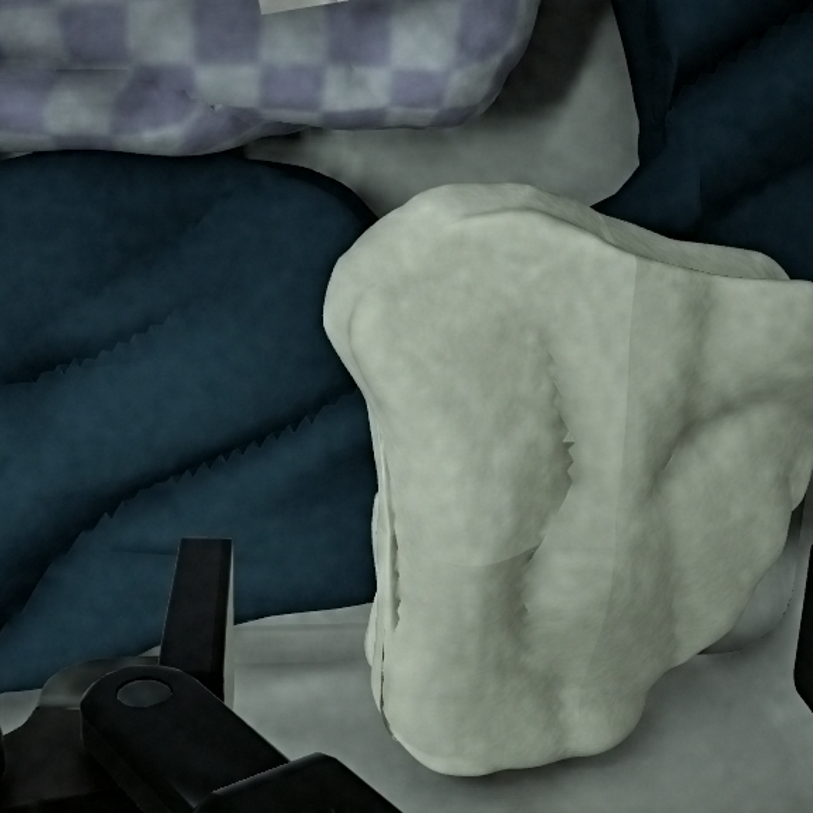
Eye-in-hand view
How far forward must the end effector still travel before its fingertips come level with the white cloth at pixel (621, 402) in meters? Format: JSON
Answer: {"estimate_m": 0.089}
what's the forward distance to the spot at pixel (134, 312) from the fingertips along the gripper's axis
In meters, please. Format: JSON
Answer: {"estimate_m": 0.126}
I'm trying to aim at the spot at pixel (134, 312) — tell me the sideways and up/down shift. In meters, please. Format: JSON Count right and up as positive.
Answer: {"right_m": -0.063, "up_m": 0.009}
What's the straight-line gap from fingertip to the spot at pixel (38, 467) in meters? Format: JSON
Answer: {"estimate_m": 0.148}
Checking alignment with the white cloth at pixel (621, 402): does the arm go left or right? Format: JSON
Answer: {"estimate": "right"}
